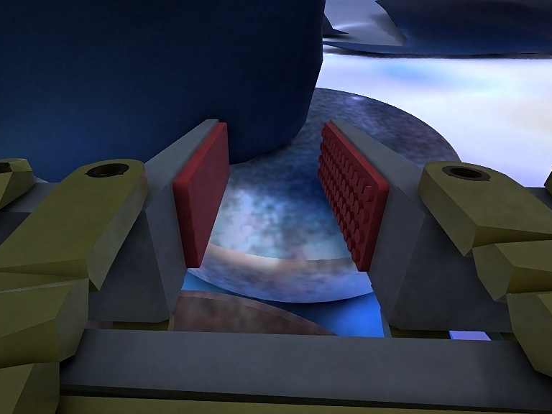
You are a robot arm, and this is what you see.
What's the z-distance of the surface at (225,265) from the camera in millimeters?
84
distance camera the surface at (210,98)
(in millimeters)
101
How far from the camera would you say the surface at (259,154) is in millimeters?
119
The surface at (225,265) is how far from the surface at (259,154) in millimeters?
55
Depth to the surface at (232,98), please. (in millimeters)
102
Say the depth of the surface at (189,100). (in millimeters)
100
